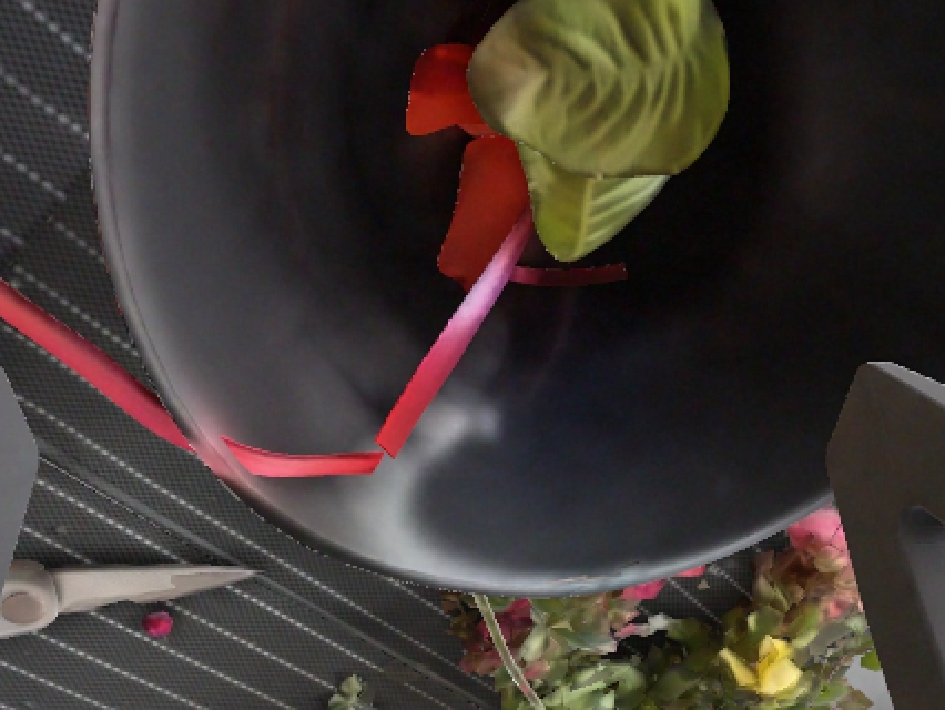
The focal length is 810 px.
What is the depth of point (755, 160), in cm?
25.6
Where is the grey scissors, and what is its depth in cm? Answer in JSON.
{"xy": [96, 586], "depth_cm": 30.6}
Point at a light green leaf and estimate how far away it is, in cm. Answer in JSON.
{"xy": [564, 205], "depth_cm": 23.7}
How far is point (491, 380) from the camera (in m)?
0.270
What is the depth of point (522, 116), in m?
0.220
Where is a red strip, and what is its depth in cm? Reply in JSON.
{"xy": [478, 216], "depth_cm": 24.2}
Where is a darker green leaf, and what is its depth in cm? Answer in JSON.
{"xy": [668, 67], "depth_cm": 22.6}
